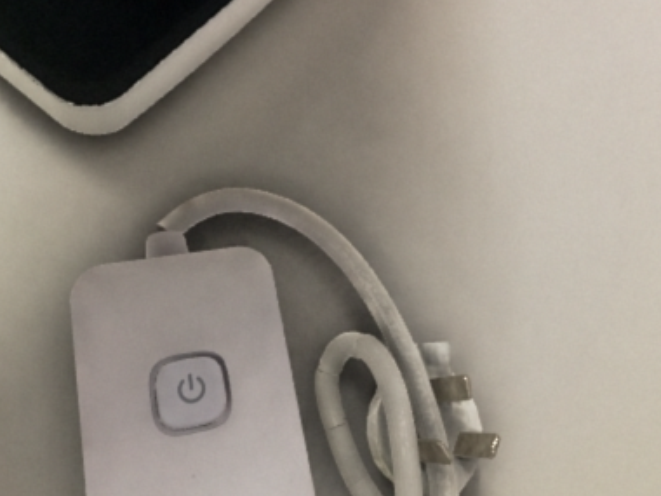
(1) How far apart, point to point, are the white power strip at pixel (216, 354) and the white electrical accessory at pixel (402, 428)?
Solution: around 0.050 meters
(2) Ranking the spot at (559, 119) and the white power strip at pixel (216, 354) by distance from the camera, which comes out farther?
Solution: the spot at (559, 119)
(3) depth check: the white electrical accessory at pixel (402, 428) beyond the spot at (651, 204)?
Solution: no
(4) the depth at the spot at (202, 147)?
Solution: around 0.191 meters
(5) Identify the one closer to the camera: the spot at (307, 425) or the spot at (79, 333).
Solution: the spot at (79, 333)
(6) What's the distance from my viewpoint to the spot at (451, 392)?
Solution: around 0.158 meters
(7) Does the spot at (9, 401) fall at a range of less than 0.063 meters from the camera?
Solution: no
